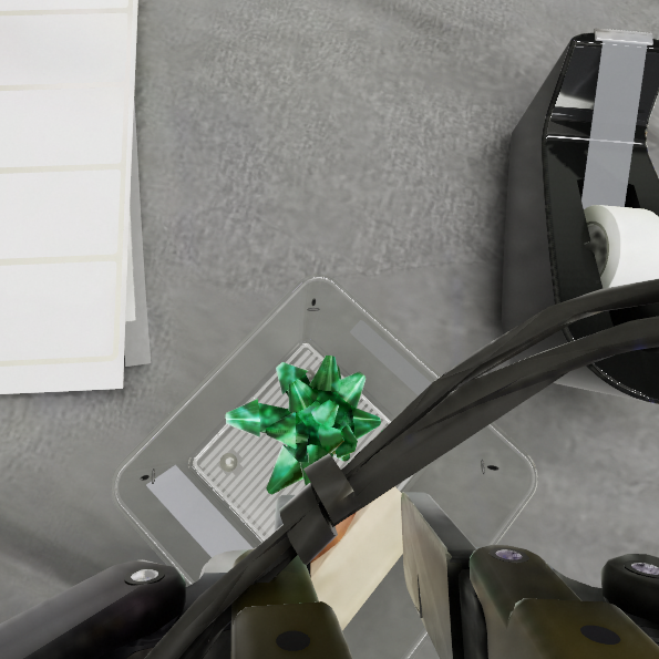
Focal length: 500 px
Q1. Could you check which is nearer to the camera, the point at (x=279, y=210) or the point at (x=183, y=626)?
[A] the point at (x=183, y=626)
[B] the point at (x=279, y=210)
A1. [A] the point at (x=183, y=626)

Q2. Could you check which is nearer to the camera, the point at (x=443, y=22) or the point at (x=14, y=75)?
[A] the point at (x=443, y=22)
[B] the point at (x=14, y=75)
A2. [B] the point at (x=14, y=75)

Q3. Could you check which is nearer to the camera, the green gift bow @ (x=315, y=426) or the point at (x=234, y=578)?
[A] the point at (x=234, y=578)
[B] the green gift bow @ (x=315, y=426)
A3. [A] the point at (x=234, y=578)

